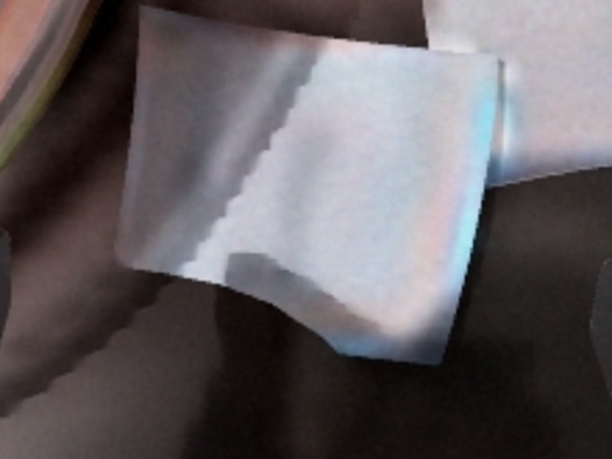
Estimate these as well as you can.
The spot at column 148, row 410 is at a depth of 150 mm.
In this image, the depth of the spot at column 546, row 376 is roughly 155 mm.
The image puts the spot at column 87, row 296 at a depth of 150 mm.
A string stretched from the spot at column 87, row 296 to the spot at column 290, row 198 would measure 37 mm.
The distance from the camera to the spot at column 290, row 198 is 150 mm.
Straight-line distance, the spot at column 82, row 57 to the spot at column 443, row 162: 62 mm.
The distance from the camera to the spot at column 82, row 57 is 151 mm.
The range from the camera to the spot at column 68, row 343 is 149 mm.
